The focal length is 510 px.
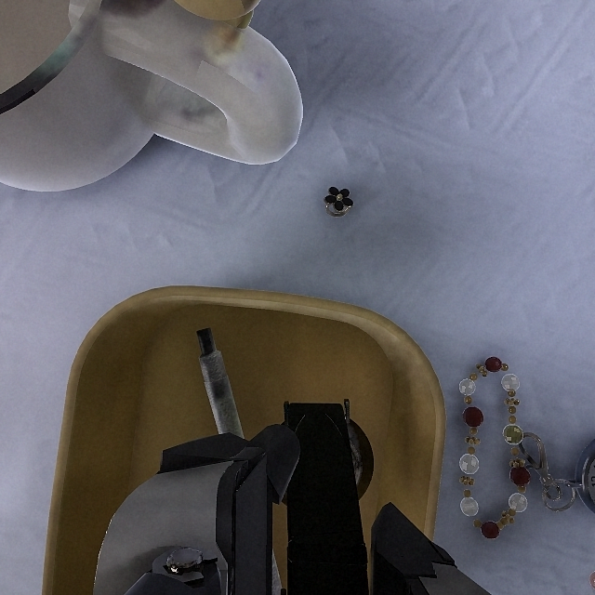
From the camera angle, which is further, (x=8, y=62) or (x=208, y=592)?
(x=8, y=62)

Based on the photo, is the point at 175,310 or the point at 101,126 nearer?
the point at 101,126

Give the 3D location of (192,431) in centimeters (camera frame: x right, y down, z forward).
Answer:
(-4.4, 5.6, 21.4)

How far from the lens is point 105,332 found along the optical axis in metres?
0.17

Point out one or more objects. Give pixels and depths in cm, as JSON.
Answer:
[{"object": "black flower jewelry", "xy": [339, 207], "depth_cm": 20.4}, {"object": "silver pocket watch", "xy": [587, 466], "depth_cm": 21.3}, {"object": "pen", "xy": [226, 416], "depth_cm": 20.4}]

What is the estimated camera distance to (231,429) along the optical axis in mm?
204

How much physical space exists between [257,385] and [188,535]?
0.439ft

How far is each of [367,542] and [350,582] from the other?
0.379ft

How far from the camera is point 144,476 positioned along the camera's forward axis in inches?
8.48

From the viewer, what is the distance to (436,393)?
161 mm

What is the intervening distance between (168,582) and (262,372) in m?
0.15

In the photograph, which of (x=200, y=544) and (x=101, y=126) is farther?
(x=101, y=126)

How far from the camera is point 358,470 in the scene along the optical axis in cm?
17.4

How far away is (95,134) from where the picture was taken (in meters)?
0.16

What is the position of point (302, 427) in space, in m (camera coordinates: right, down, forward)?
(0.001, 0.032, 0.127)

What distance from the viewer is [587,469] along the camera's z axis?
8.37 inches

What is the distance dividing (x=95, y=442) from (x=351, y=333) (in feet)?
0.35

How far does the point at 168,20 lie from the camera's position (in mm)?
122
